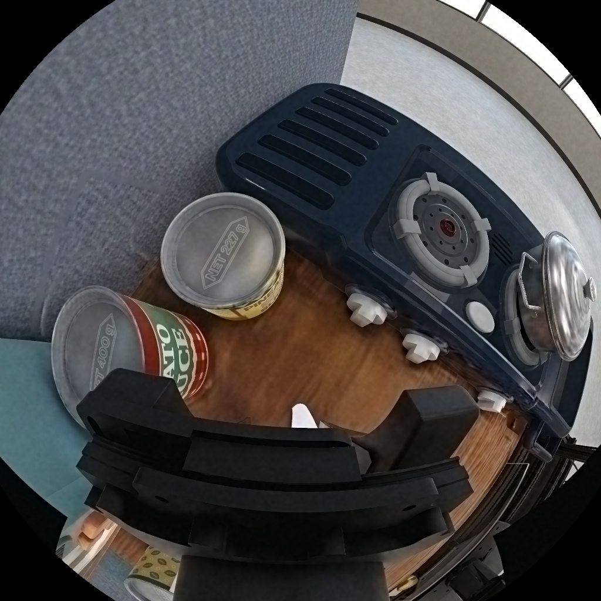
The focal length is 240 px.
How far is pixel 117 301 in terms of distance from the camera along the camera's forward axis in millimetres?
84

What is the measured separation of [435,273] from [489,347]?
0.068 meters

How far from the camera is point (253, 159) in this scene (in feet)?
0.454

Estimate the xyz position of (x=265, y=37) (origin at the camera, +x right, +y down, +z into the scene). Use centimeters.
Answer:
(-2.4, -17.9, 9.4)

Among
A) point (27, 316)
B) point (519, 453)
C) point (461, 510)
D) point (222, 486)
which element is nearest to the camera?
point (222, 486)

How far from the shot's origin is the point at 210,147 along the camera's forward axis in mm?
149

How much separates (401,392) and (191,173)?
0.226 meters

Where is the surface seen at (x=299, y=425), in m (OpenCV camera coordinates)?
(-0.001, 0.084, 0.148)

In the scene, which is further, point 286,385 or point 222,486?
point 286,385

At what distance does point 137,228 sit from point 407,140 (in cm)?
21.8

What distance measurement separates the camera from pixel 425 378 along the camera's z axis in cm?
16.4

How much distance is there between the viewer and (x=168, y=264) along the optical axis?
111 mm

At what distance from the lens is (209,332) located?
15.9 centimetres

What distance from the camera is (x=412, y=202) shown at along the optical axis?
137 millimetres

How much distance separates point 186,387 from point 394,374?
5.48 inches

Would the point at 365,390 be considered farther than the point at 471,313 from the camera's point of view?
Yes

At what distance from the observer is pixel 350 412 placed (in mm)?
156

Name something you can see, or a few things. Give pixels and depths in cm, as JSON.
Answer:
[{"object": "stove knob", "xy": [417, 345], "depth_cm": 14.1}, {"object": "silver pot lid", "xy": [563, 288], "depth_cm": 8.7}]
